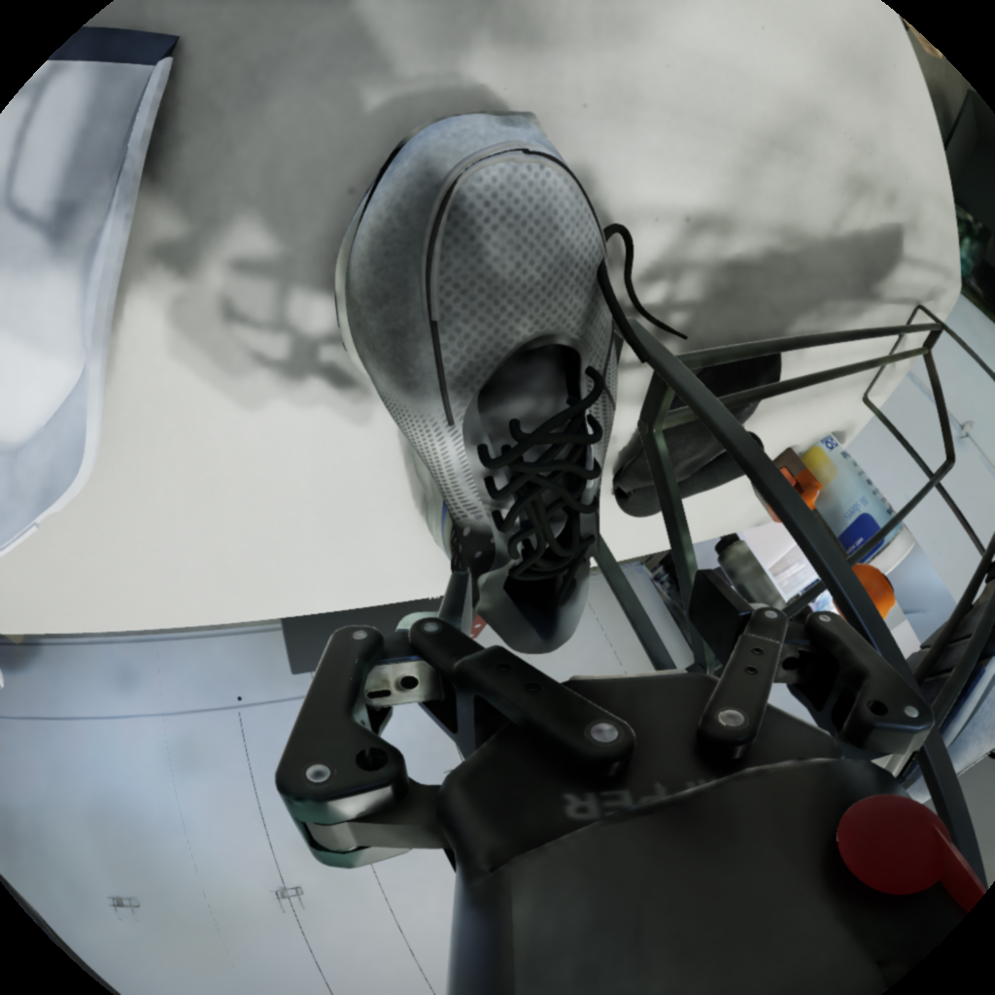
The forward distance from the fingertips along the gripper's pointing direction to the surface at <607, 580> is 0.130 m.
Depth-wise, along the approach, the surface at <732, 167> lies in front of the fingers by 0.034 m.
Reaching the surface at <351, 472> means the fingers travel 0.116 m to the left, 0.031 m up and 0.068 m forward.
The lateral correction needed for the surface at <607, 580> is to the right.
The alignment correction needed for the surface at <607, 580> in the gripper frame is 0.045 m to the right and 0.061 m down.
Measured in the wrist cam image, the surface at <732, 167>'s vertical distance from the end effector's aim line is 0.199 m up.
